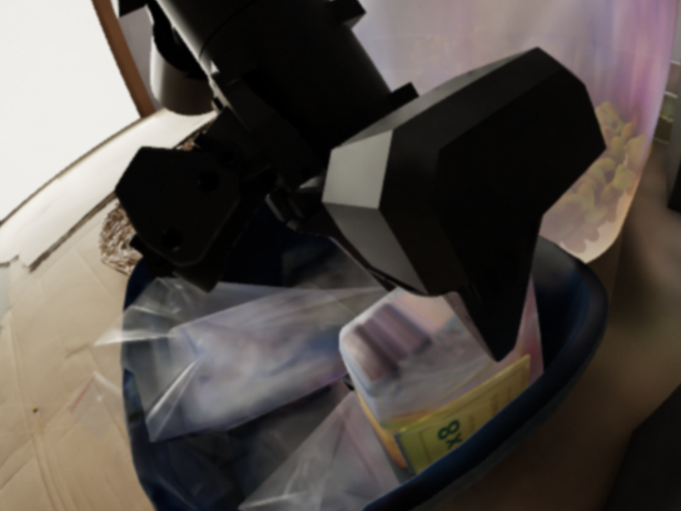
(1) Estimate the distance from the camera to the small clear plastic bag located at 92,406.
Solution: Around 0.266 m
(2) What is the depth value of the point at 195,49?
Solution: Around 0.110 m
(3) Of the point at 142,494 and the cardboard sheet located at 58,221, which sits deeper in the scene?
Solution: The cardboard sheet located at 58,221
